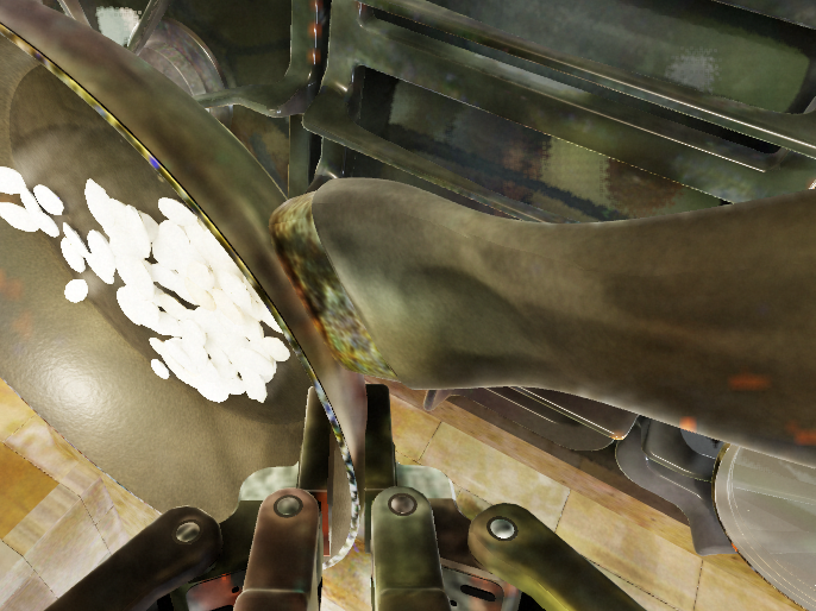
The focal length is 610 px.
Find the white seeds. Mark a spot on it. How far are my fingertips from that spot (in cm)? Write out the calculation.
Where the fingertips would meet: pixel (349, 412), depth ≈ 16.5 cm
White seeds: pixel (176, 243), depth ≈ 18.4 cm
Forward = object depth - fingertip depth = 18.4 - 16.5 = 1.9 cm
Right of the fingertips ≈ -5.2 cm
Down from the fingertips ≈ -4.8 cm
Distance = √(forward² + right² + down²) = √(1.9² + (-5.2)² + (-4.8)²) = 7.3 cm
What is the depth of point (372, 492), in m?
0.13
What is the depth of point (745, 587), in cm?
41.7
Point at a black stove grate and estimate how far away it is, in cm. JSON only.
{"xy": [506, 96], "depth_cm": 26.0}
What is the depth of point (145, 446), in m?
0.26
